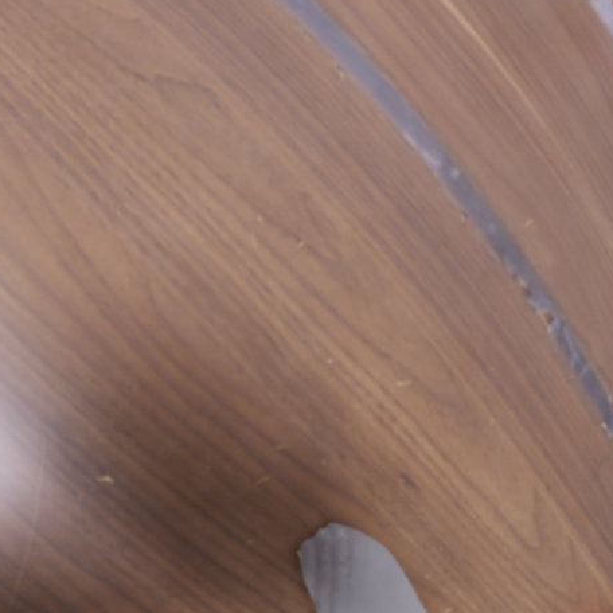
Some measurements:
(1) Give the depth of the grey duct tape at pixel (339,581) relative to the camera.
Solution: approx. 0.263 metres
(2) Give the depth of the surface at (387,488) relative to the camera.
Solution: approx. 0.279 metres
(3) Give the depth of the surface at (59,576) relative to the camera.
Solution: approx. 0.204 metres
(4) Give the depth of the surface at (571,27) relative to the camera.
Solution: approx. 0.404 metres
(5) Give the depth of the surface at (206,149) relative to the camera.
Solution: approx. 0.248 metres
(6) Give the depth of the surface at (426,4) relative to the camera.
Solution: approx. 0.326 metres
